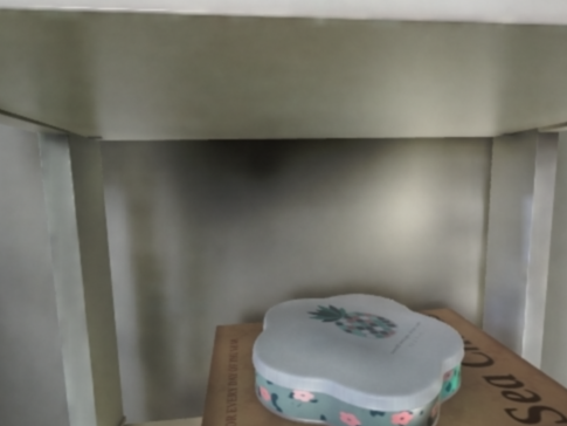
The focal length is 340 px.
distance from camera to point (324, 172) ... 29.0 centimeters
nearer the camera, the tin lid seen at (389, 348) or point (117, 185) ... the tin lid seen at (389, 348)
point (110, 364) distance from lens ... 23.9 centimeters
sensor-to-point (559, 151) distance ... 28.7 centimeters
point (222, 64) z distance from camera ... 9.9 centimeters
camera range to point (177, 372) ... 31.1 centimeters
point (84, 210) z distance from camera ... 21.5 centimeters
